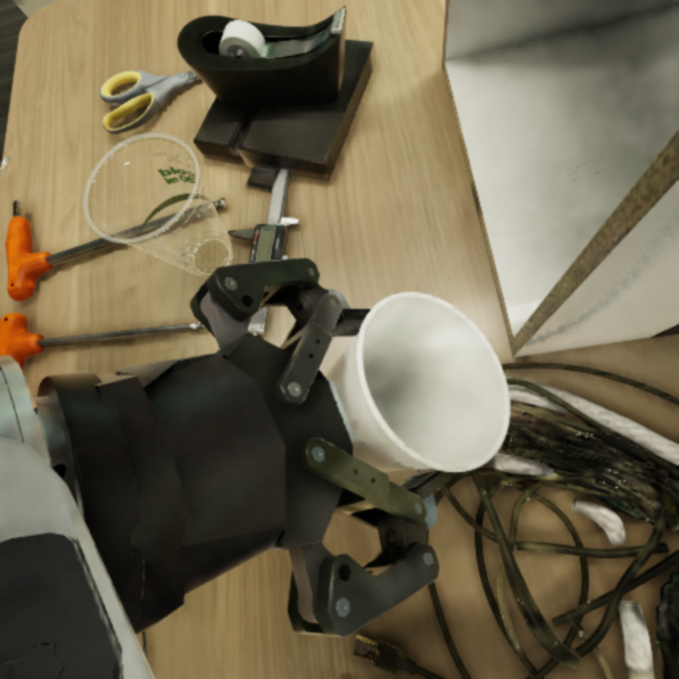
The distance from the camera to pixel 487,33 comes out to thirty-nine centimetres.
Relative to the camera, the tangled black cables at 659,495 sit at a depth of twenty-eight centimetres.
The straight-line distance between the black square block at 310,150 and the tangled black cables at 659,495 is thirty-nine centimetres.
In terms of distance to the camera, between the white cup at 448,394 and the black tape dispenser at 267,51 the larger belongs to the black tape dispenser.
The clear cup at 155,219 lies at a distance from the white cup at 448,394 of about thirty centimetres.
Comparing how far the black square block at 310,150 and the scissors at 146,90 are from the camera, the nearer is the black square block.
Along the camera's viewing axis, the clear cup at 155,219 is thirty-seven centimetres out.
